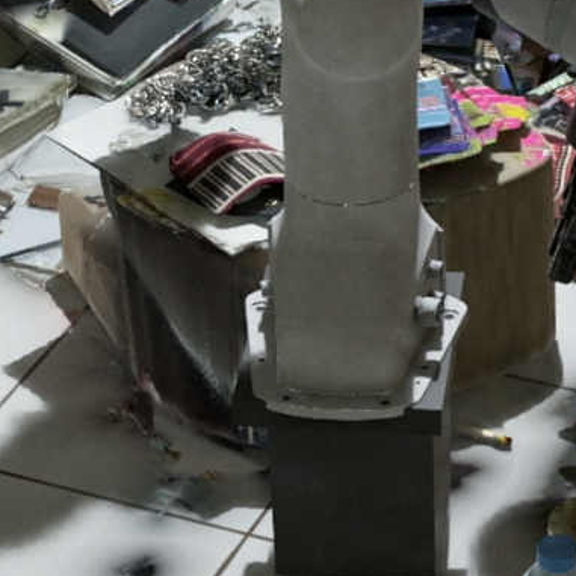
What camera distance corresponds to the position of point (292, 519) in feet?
8.777

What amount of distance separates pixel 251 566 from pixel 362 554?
106mm

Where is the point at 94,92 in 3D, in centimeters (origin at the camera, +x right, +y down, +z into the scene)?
(-21.1, -21.3, 342.1)

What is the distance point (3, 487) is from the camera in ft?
9.330

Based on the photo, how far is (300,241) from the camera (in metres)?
2.536

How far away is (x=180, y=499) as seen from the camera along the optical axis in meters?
2.814

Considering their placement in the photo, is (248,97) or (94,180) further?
(94,180)

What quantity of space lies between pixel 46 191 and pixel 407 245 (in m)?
0.789

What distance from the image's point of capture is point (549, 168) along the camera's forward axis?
2.883 metres

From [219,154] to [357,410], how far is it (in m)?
0.416

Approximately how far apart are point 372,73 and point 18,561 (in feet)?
2.056

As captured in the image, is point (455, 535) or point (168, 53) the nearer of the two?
point (455, 535)

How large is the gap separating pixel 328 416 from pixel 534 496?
0.347 meters

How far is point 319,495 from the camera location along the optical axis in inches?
104.61

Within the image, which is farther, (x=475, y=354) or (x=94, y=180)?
(x=94, y=180)

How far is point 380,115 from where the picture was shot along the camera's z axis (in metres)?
2.466

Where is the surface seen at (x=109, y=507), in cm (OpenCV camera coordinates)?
(-16.0, 19.7, 281.1)

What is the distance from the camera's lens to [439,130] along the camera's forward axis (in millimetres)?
2836

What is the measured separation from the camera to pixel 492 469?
9.263 ft

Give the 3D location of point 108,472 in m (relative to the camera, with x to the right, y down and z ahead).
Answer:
(-0.164, 0.168, 2.853)

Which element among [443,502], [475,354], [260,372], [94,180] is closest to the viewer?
[260,372]

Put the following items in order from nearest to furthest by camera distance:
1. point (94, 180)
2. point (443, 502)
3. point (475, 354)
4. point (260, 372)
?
point (260, 372), point (443, 502), point (475, 354), point (94, 180)

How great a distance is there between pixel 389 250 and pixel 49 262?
701 millimetres
